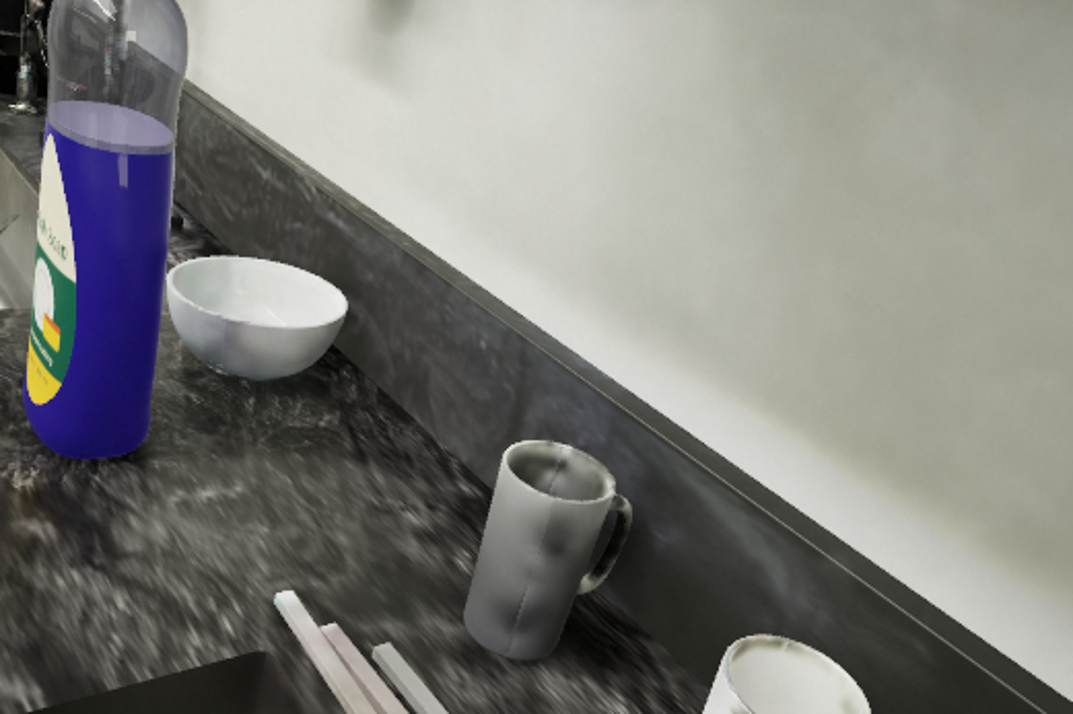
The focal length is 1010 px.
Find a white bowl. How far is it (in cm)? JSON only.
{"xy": [225, 332], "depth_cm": 63.4}
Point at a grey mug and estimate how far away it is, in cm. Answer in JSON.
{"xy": [557, 523], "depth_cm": 45.1}
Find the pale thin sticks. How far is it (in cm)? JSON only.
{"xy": [367, 702], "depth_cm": 43.0}
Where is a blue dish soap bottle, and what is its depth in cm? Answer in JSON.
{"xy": [136, 91], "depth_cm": 47.2}
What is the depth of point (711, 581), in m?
0.497
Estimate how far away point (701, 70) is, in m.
0.502
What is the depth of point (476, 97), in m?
0.638
